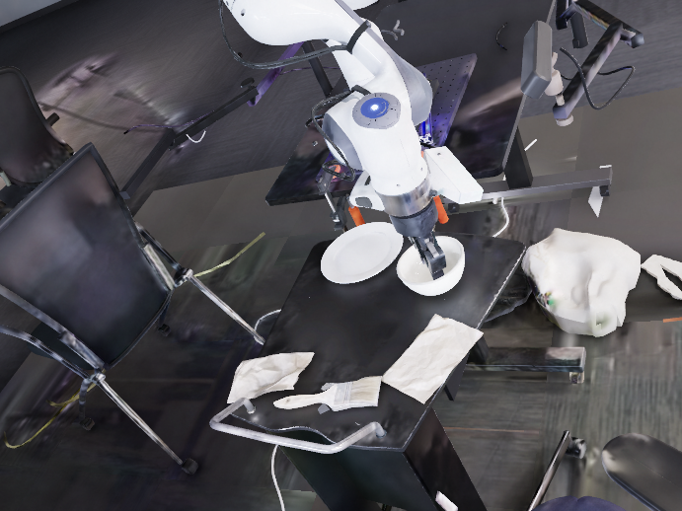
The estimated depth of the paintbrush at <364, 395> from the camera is 1.18 m.
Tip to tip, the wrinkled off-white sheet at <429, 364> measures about 0.17 m.
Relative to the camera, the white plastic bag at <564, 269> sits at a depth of 2.07 m.
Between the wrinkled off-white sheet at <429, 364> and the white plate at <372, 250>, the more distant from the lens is the white plate.
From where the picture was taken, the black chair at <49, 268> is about 1.97 m away.
